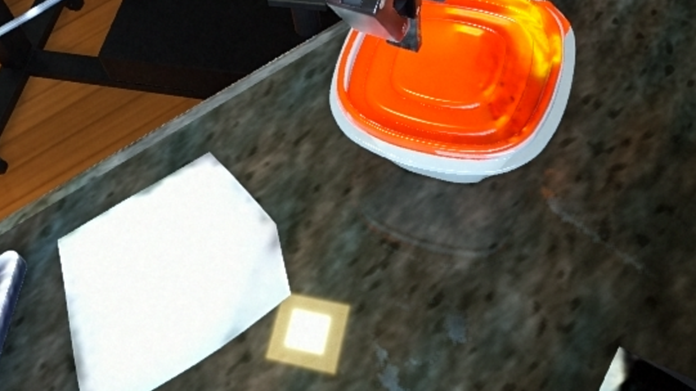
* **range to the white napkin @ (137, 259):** 0.643 metres
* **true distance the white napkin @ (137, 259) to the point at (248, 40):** 1.088 metres
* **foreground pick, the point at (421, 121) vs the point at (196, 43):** the point at (421, 121)
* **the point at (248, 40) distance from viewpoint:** 1.661 metres
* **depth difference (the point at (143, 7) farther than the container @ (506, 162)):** 1.161 metres
